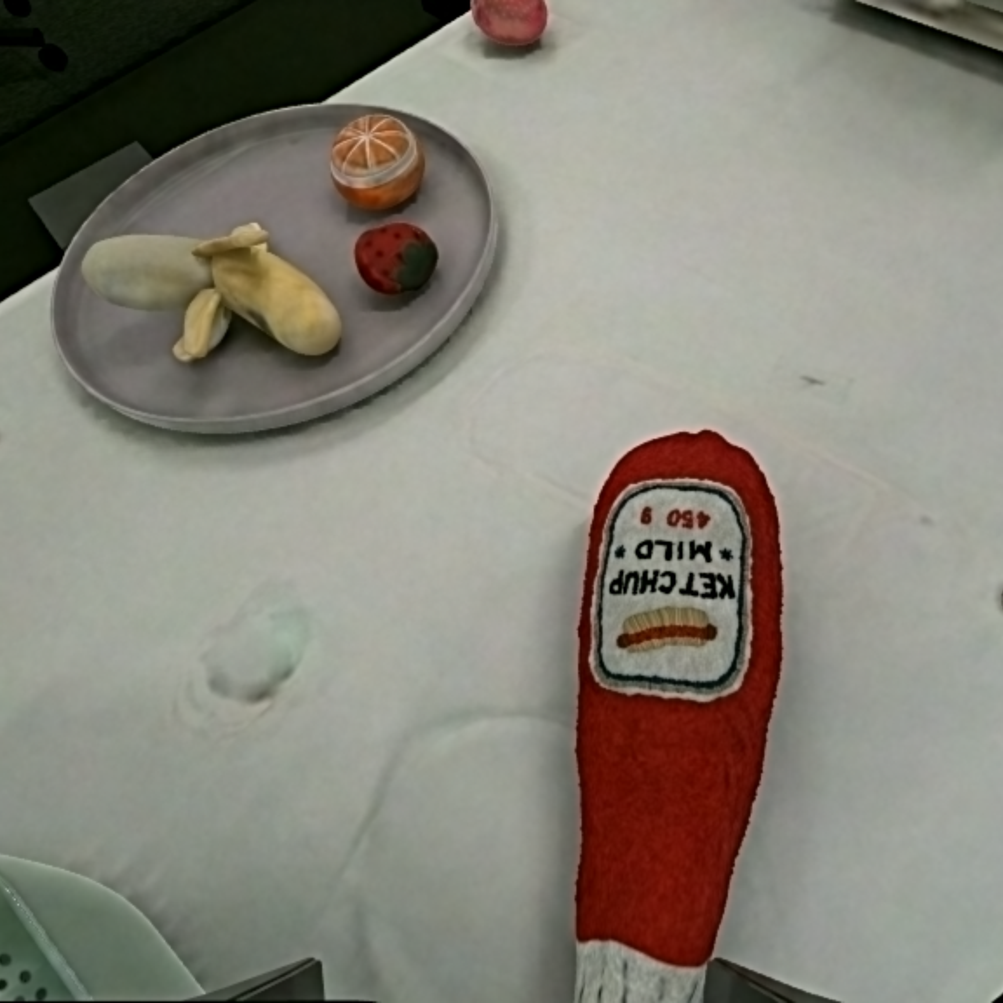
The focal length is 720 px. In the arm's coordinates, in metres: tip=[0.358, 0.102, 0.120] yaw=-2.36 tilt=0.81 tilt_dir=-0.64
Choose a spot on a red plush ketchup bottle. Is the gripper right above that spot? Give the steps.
Red plush ketchup bottle: pixel (693, 641)
Spot straight below the gripper: (579, 943)
Offset right in the image ≈ 0.044 m
Offset up in the image ≈ 0.086 m
Image right, in the arm's axes = (cos(yaw), sin(yaw)) = (cos(-2.36), sin(-2.36)) = (-0.710, -0.704)
Image up, in the arm's axes = (-sin(yaw), cos(yaw)) = (0.704, -0.710)
Move = offset right * image right + offset up * image up = 0.044 * (-0.710, -0.704) + 0.086 * (0.704, -0.710) = (0.029, -0.092) m
Target = tip + move = (0.358, 0.102) + (0.029, -0.092) = (0.387, 0.010) m
Length of the move = sqrt(0.029^2 + (-0.092)^2) = 0.096 m
Lined up (within 0.02 m)? 0.096 >= 0.02, so no
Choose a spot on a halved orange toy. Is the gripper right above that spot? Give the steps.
Halved orange toy: pixel (376, 176)
Spot straight below the gripper: (579, 943)
Offset right in the image ≈ -0.115 m
Offset up in the image ≈ 0.391 m
Image right, in the arm's axes = (cos(yaw), sin(yaw)) = (cos(-2.36), sin(-2.36)) = (-0.710, -0.704)
Image up, in the arm's axes = (-sin(yaw), cos(yaw)) = (0.704, -0.710)
Move = offset right * image right + offset up * image up = -0.115 * (-0.710, -0.704) + 0.391 * (0.704, -0.710) = (0.357, -0.197) m
Target = tip + move = (0.358, 0.102) + (0.357, -0.197) = (0.715, -0.095) m
Length of the move = sqrt(0.357^2 + (-0.197)^2) = 0.408 m
Lined up (within 0.02 m)? 0.408 >= 0.02, so no
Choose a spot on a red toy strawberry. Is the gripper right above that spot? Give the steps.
Red toy strawberry: pixel (385, 255)
Spot straight below the gripper: (579, 943)
Offset right in the image ≈ -0.100 m
Offset up in the image ≈ 0.319 m
Image right, in the arm's axes = (cos(yaw), sin(yaw)) = (cos(-2.36), sin(-2.36)) = (-0.710, -0.704)
Image up, in the arm's axes = (-sin(yaw), cos(yaw)) = (0.704, -0.710)
Move = offset right * image right + offset up * image up = -0.100 * (-0.710, -0.704) + 0.319 * (0.704, -0.710) = (0.296, -0.156) m
Target = tip + move = (0.358, 0.102) + (0.296, -0.156) = (0.654, -0.054) m
Length of the move = sqrt(0.296^2 + (-0.156)^2) = 0.335 m
Lined up (within 0.02 m)? 0.335 >= 0.02, so no
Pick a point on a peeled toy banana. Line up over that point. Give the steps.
Peeled toy banana: pixel (122, 269)
Spot straight below the gripper: (579, 943)
Offset right in the image ≈ -0.222 m
Offset up in the image ≈ 0.290 m
Image right, in the arm's axes = (cos(yaw), sin(yaw)) = (cos(-2.36), sin(-2.36)) = (-0.710, -0.704)
Image up, in the arm's axes = (-sin(yaw), cos(yaw)) = (0.704, -0.710)
Move = offset right * image right + offset up * image up = -0.222 * (-0.710, -0.704) + 0.290 * (0.704, -0.710) = (0.362, -0.050) m
Target = tip + move = (0.358, 0.102) + (0.362, -0.050) = (0.720, 0.052) m
Length of the move = sqrt(0.362^2 + (-0.050)^2) = 0.365 m
Lined up to begin with (within 0.02 m)? 0.365 >= 0.02, so no
